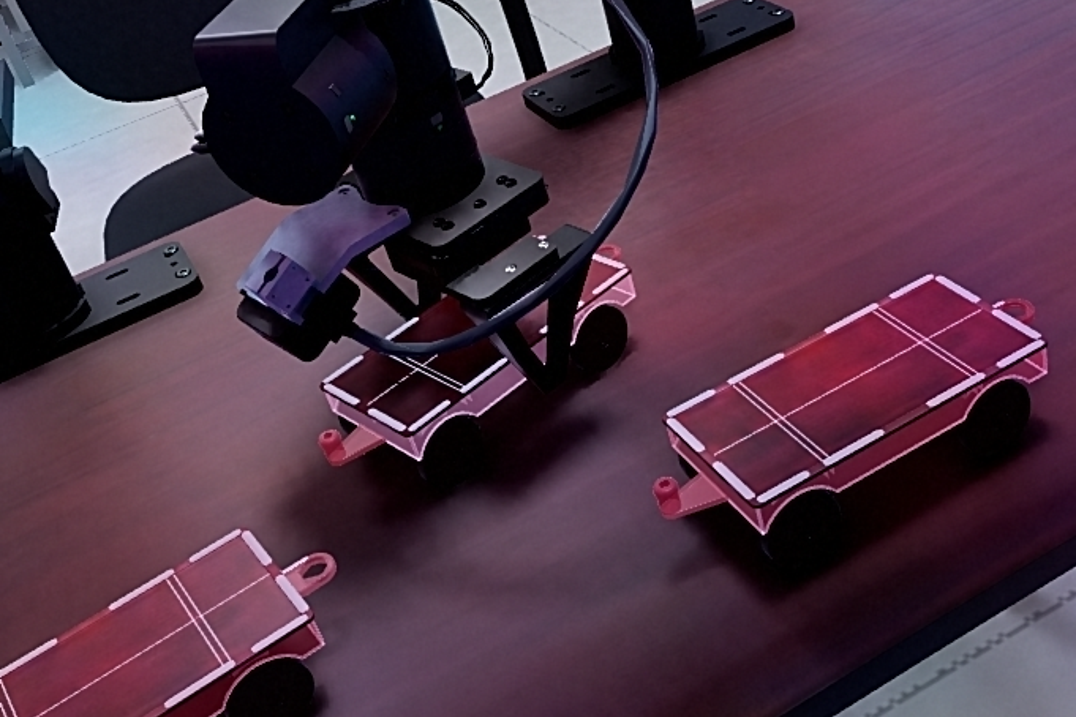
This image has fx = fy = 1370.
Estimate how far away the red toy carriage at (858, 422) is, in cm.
58.3
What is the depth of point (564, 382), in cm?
70.5
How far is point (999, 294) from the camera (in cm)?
68.4
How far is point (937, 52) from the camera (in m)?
0.918
